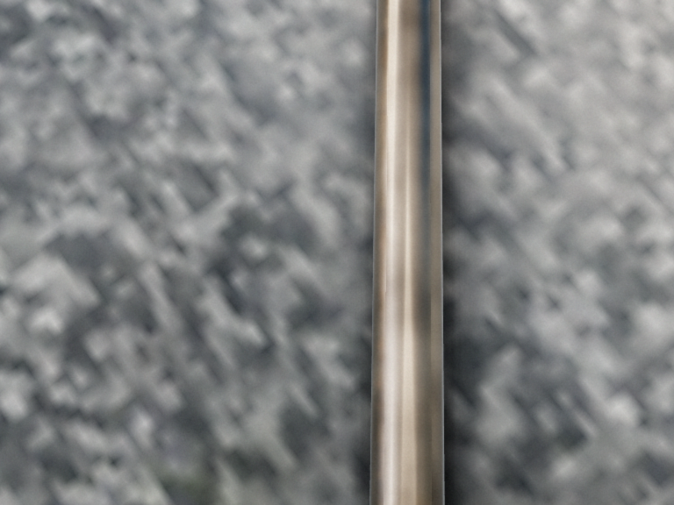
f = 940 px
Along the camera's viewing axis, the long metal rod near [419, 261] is 4.5 inches out.
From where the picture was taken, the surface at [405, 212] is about 4.6 inches away.
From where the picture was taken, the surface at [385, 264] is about 4.6 inches away.
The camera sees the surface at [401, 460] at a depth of 4.3 inches.
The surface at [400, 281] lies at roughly 4.5 inches from the camera.
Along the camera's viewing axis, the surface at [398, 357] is 4.4 inches out.
